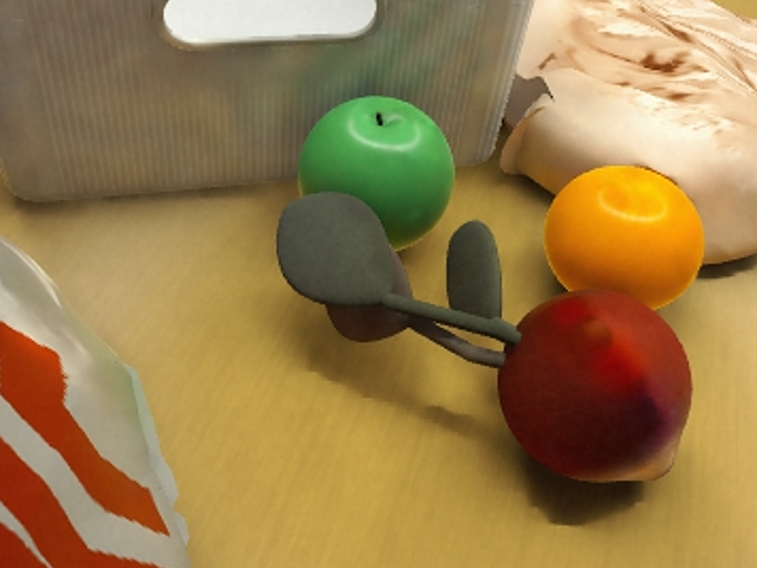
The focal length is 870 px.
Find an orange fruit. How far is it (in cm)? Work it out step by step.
Position in the image: (621, 254)
Opposite edges: (546, 216), (703, 251)
Size in pixels = √((703 - 546)² + (251 - 216)²) = 161 px
True size ≈ 7.6 cm
Depth = focal length · true size / size in pixels = 870 · 7.6 / 161 = 41.1 cm
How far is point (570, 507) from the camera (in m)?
0.36
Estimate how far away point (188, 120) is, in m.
0.43
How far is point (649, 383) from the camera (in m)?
0.32
